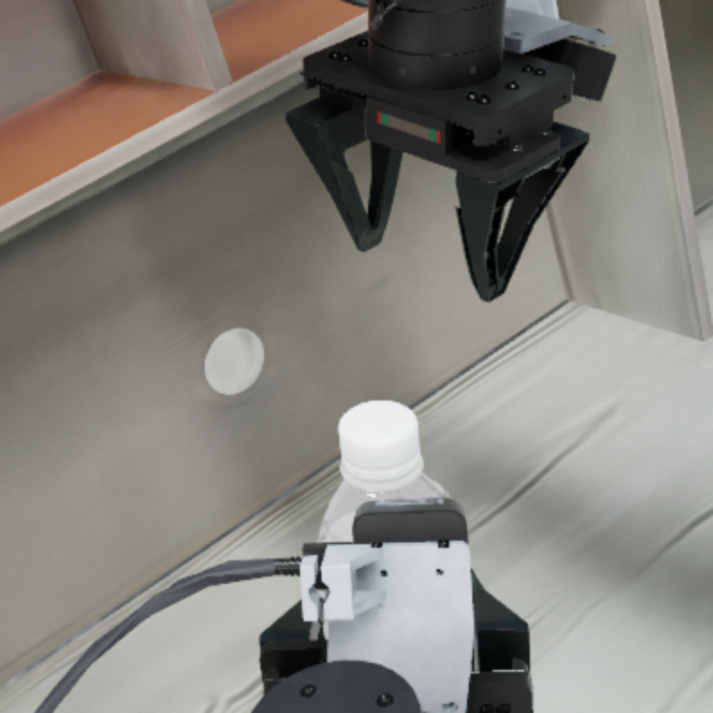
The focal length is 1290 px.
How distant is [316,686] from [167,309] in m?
0.465

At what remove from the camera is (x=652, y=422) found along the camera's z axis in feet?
2.953

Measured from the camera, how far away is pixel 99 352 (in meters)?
0.817

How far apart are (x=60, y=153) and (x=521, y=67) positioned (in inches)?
9.62

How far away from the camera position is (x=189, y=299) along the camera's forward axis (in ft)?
2.778

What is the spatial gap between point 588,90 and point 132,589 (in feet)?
1.573

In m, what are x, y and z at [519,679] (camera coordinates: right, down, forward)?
(0.061, 0.121, 0.492)

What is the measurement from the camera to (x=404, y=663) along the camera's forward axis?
1.559 ft

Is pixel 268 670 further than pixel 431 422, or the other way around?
pixel 431 422

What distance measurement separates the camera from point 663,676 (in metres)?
0.713

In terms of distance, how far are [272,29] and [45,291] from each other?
0.212 m

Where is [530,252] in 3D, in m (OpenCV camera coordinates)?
(0.136, -0.082, 1.026)

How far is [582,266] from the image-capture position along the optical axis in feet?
3.360

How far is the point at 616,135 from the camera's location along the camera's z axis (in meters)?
0.916

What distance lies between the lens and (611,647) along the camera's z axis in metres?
0.739

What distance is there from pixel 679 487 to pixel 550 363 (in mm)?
182

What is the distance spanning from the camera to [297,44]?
2.268ft

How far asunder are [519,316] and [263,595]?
0.328 metres

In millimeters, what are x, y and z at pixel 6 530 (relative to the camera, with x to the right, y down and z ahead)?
(-225, 112, 812)
